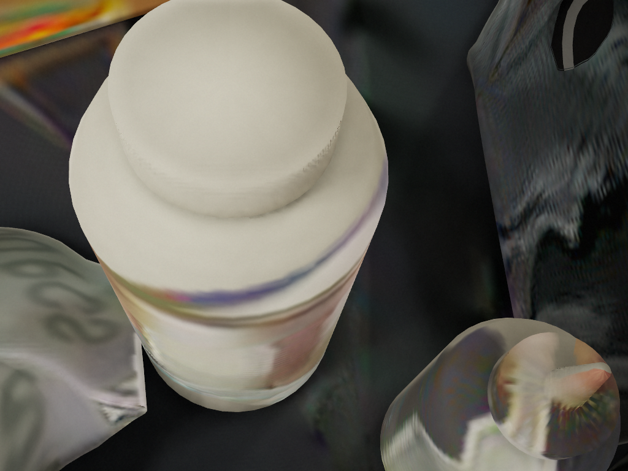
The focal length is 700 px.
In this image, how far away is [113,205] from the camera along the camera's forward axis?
0.177 meters

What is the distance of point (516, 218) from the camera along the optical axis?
33.4 centimetres

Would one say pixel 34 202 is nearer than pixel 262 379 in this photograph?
No

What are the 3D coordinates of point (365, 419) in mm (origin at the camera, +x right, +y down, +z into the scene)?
(24, 88, 333)

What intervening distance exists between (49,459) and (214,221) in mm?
138

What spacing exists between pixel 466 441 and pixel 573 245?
5.39 inches

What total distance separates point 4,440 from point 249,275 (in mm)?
133

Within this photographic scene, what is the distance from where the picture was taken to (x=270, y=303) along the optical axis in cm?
18.5

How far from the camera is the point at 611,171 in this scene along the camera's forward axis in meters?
0.339

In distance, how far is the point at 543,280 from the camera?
323 mm

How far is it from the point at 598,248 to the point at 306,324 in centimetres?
16.4

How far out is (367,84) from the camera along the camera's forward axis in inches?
16.23

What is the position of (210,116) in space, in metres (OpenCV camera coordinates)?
(-0.024, -0.028, 0.162)

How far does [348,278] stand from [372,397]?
0.146 m

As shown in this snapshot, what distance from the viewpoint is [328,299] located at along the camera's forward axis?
0.209 meters

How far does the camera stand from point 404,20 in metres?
0.434

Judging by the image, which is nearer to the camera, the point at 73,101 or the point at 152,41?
the point at 152,41

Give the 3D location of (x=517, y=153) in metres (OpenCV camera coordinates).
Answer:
(0.101, -0.041, 0.348)

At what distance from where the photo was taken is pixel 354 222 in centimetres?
18.7

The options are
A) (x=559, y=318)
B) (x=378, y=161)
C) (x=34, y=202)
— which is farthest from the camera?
(x=34, y=202)

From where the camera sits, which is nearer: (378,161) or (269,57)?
(269,57)

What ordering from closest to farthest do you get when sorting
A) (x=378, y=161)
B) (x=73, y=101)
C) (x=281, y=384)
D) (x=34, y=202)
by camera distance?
(x=378, y=161) < (x=281, y=384) < (x=34, y=202) < (x=73, y=101)

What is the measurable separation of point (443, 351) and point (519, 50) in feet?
0.619
